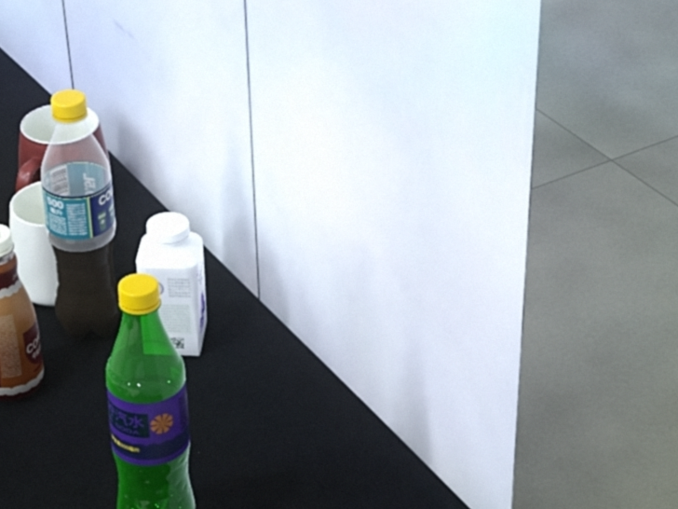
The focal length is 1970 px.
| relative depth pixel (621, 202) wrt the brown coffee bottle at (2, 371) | 1.7 m. |
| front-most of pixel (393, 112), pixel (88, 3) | Pixel (393, 112). |
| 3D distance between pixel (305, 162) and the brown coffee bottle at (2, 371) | 0.3 m. |
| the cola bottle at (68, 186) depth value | 1.7 m. |
